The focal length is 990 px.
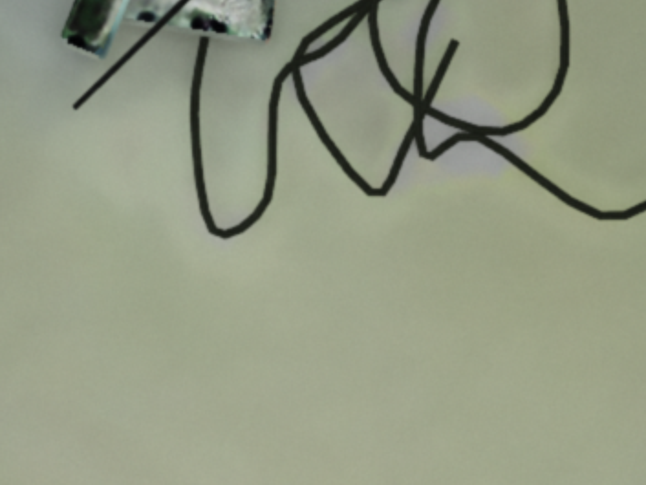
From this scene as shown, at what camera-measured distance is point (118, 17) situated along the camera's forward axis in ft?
2.425

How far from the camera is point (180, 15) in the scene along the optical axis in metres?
0.768

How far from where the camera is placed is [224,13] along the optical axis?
77.1cm

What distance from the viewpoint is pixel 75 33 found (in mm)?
729

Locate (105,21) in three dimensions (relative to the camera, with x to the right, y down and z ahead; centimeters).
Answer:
(-16.6, -17.3, 73.1)

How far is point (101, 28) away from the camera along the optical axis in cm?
73.1

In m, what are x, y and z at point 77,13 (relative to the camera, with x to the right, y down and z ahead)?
(-0.186, -0.179, 0.729)

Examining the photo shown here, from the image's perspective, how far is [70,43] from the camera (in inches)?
28.78

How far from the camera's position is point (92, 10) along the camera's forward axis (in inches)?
28.74

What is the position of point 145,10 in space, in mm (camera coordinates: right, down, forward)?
(-141, -189, 765)

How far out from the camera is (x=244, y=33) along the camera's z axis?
0.775 metres

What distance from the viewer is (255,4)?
0.773 metres
